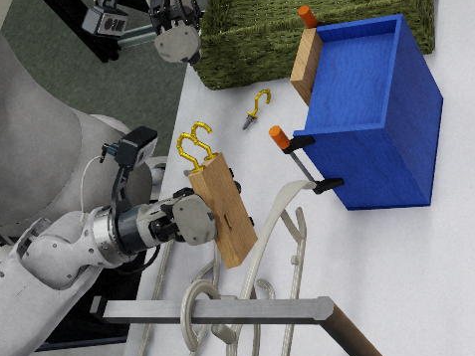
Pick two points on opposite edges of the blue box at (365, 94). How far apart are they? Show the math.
Actual size ≈ 25.5 cm
Opposite edges: (352, 210), (375, 18)
Size in pixels = √((375 − 352)² + (210 − 18)²) = 193 px
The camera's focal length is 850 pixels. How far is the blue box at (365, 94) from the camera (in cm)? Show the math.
Distance from the camera = focal length × actual size / size in pixels = 850 × 25.5 / 193 = 112.3 cm
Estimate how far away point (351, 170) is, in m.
1.05
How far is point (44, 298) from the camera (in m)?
1.06
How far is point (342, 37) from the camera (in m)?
1.09
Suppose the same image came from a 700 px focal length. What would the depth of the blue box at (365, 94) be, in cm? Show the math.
Distance from the camera = focal length × actual size / size in pixels = 700 × 25.5 / 193 = 92.5 cm
